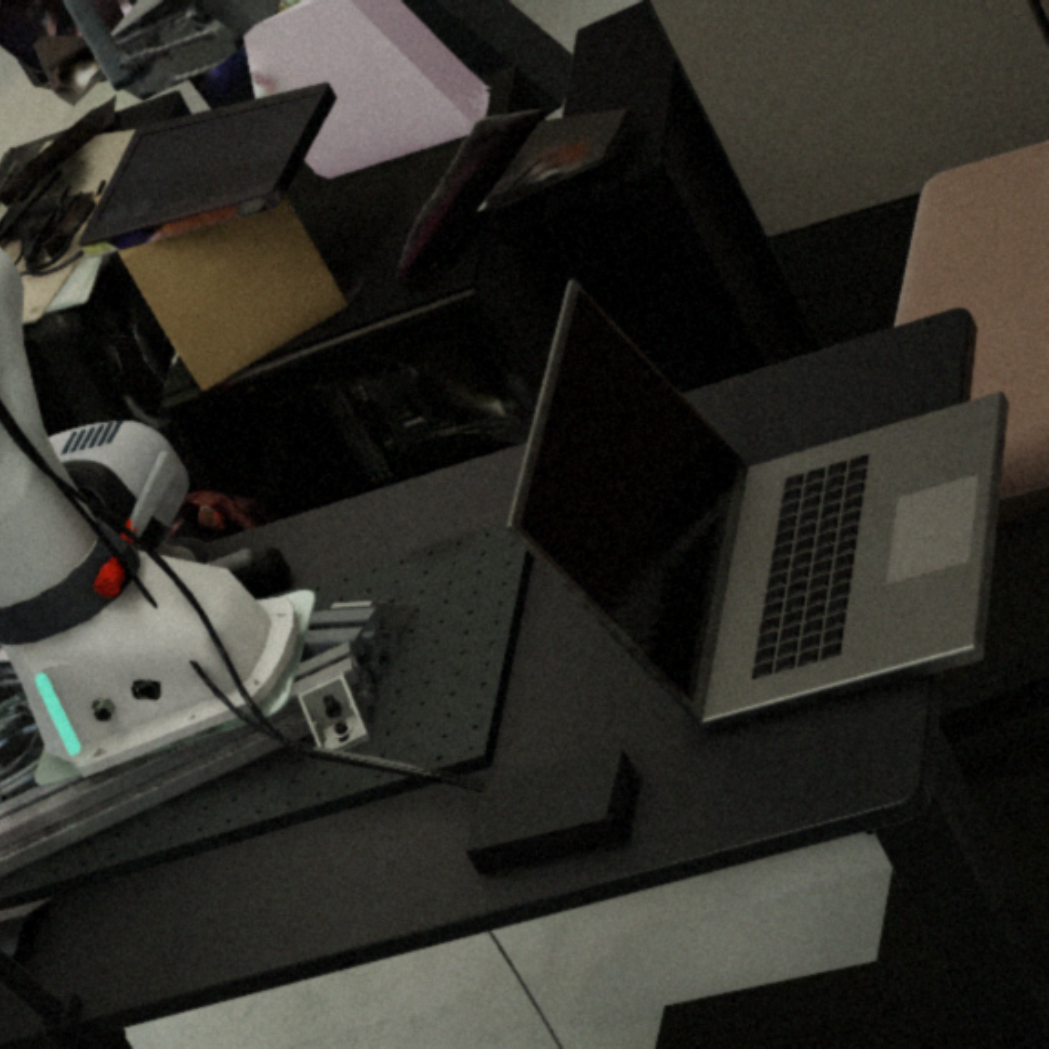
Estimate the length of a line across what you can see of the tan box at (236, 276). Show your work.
True size ≈ 17.6 cm
Edges: (160, 322), (308, 234)
Size in pixels = sqrt((308 - 160)^2 + (322 - 234)^2) = 172 px
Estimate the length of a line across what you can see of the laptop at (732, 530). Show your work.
True size ≈ 33.8 cm
Edges: (519, 474), (988, 598)
Size in pixels = sqrt((988 - 519)^2 + (598 - 474)^2) = 485 px
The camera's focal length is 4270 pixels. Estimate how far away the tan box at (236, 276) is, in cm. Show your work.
Distance = focal length * true size / size in pixels = 4270 * 17.6 / 172 = 436.9 cm
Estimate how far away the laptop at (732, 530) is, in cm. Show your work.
Distance = focal length * true size / size in pixels = 4270 * 33.8 / 485 = 297.6 cm
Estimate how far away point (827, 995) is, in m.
3.910
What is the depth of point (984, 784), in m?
4.053
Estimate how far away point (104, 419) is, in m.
4.608
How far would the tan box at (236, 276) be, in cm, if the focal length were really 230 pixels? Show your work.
Distance = focal length * true size / size in pixels = 230 * 17.6 / 172 = 23.5 cm
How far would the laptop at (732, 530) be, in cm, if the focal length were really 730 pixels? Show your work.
Distance = focal length * true size / size in pixels = 730 * 33.8 / 485 = 50.9 cm
